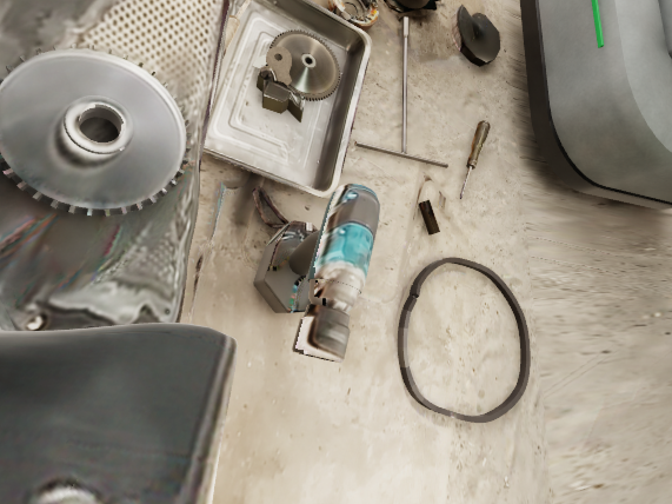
(1) Which is closest to the camera between the point at (137, 271) and the dark grey folded disc at pixel (476, 48)?
Solution: The point at (137, 271)
(2) Is it the point at (172, 173) or the teal cordless impact drill at pixel (324, 286) that's closer to the camera?
Solution: The point at (172, 173)
(3) Is the camera closer to the screwdriver at pixel (480, 126) than to the silver toothed pulley at pixel (144, 145)? Reply YES or NO.
Solution: NO
(4) Tell me if the point at (264, 286) is farther away than the toothed metal disc at pixel (307, 51). Reply YES or NO.
Solution: NO
(5) If I'm looking through this camera, how far away is the point at (172, 0) (inches)?
Solution: 11.4 inches
(6) Depth reading at the black drive belt at pixel (521, 385) (inches)?
Solution: 29.7 inches
